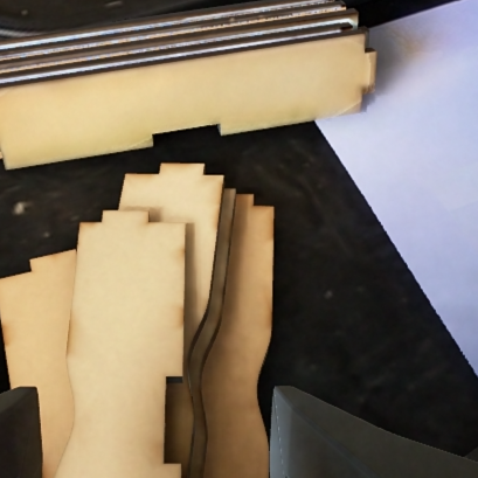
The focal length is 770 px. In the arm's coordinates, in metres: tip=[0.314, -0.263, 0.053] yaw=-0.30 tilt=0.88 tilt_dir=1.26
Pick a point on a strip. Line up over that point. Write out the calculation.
Strip: at (221, 255)
Where the gripper would land: (156, 461)
Offset right in the picture ≈ 0.012 m
Offset up in the picture ≈ 0.045 m
Picture right, in the arm's axes = (cos(yaw), sin(yaw)) = (cos(-0.30), sin(-0.30)) = (0.955, -0.296)
Picture up, in the arm's axes = (-sin(yaw), cos(yaw)) = (0.296, 0.955)
Move = offset right · picture right + offset up · picture up = 0.012 · (0.955, -0.296) + 0.045 · (0.296, 0.955) = (0.025, 0.039) m
Target = tip + move = (0.314, -0.263) + (0.025, 0.039) = (0.339, -0.224) m
Length of the move = √(0.025² + 0.039²) = 0.046 m
Lined up already (within 0.02 m)? 0.046 ≥ 0.02, so no
